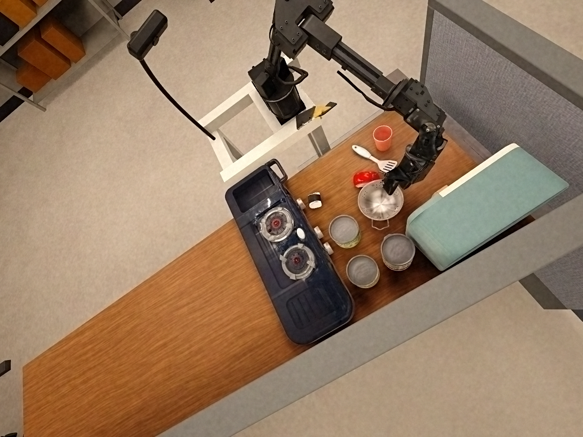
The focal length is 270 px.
**Question:** Point [73, 386] vs the dark blue stove at [273, 222]: is the first one nearer the camera? Return JSON.
**Answer:** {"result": false}

**Question:** Which is the closer of the two, the silver bowl at [386, 205] or point [287, 29]? Return JSON.
**Answer:** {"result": "point [287, 29]"}

**Question:** Give the 3D distance separating the pink cup at [380, 135] and the silver bowl at [386, 205]. [metres] Return JSON.
**Answer:** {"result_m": 0.180}

**Question:** Camera distance of point [211, 388]? [metres] Return JSON.
**Answer:** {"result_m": 0.641}

**Question:** Estimate the camera's range to the pink cup at [380, 135]. [metres] Return JSON.
**Answer:** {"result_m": 0.665}

**Question:** I'd like to know the distance between point [380, 284] and the dark blue stove at [273, 222]. [metres] Return JSON.
**Answer:** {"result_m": 0.278}

**Question:** how about point [252, 236], is it farther than 1.6 m from the camera
Return JSON.
**Answer:** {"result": false}

